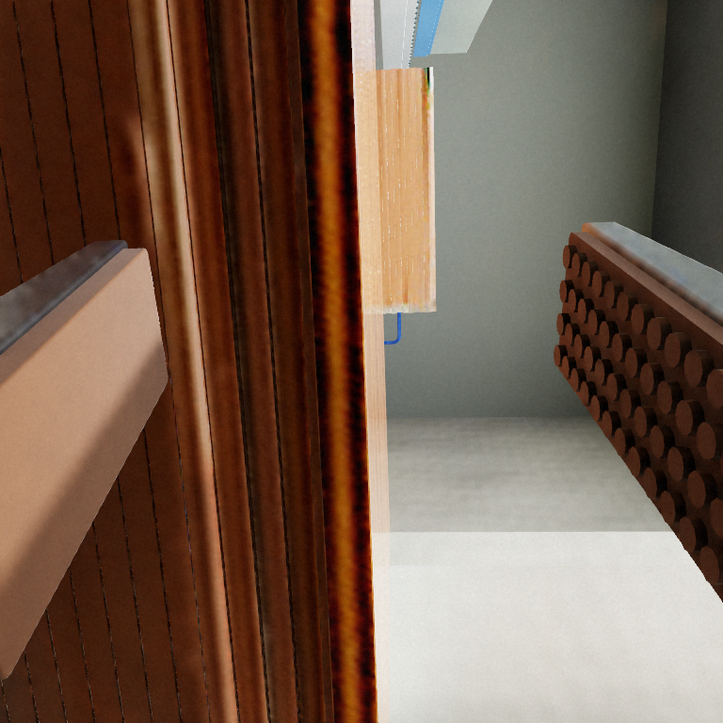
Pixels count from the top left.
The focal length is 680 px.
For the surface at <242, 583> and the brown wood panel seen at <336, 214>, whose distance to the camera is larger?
surface at <242, 583>
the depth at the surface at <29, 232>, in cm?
17
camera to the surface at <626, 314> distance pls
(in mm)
72
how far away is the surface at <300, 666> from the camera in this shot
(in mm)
206
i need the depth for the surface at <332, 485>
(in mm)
124
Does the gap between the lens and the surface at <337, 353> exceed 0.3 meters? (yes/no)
no
